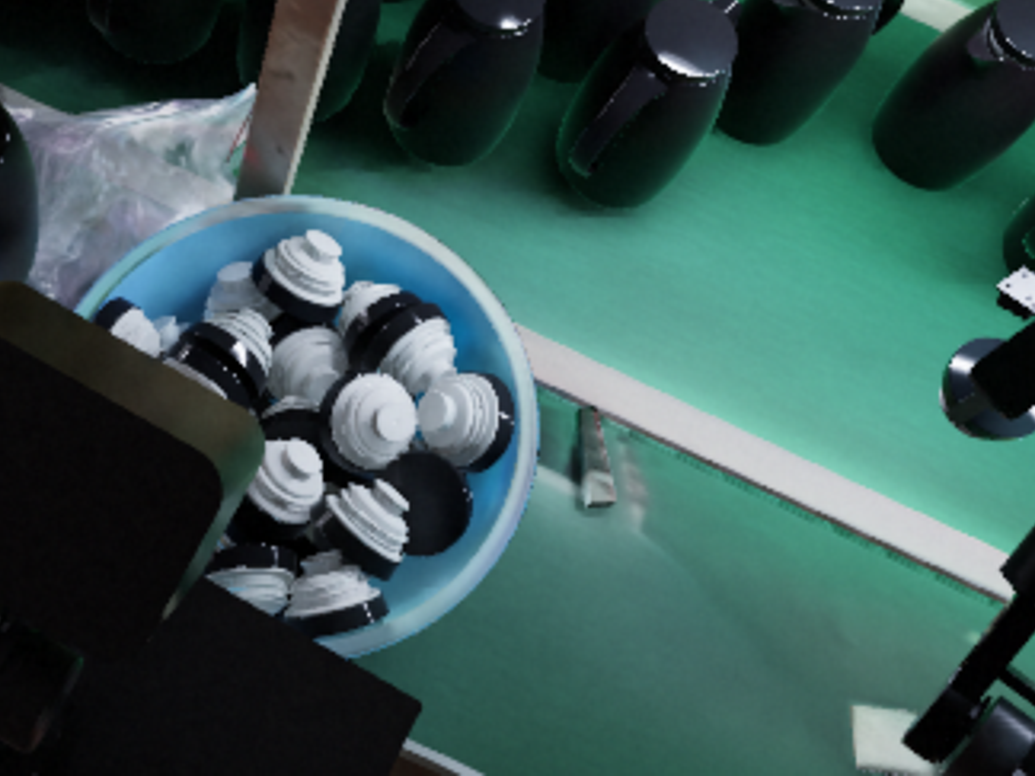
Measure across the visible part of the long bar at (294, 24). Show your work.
Actual span ~ 4.5 cm
Opposite edges: (271, 19), (334, 34)
Apparent span = sqrt((334 - 271)**2 + (34 - 19)**2) = 65 px
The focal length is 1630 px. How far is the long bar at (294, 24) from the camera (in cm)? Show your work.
Depth = focal length * actual span / apparent span = 1630 * 4.5 / 65 = 112.8 cm
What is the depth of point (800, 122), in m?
1.50
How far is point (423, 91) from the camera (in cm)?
138.6
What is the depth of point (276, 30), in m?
1.11
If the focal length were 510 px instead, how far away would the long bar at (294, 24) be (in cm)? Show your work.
Depth = focal length * actual span / apparent span = 510 * 4.5 / 65 = 35.3 cm
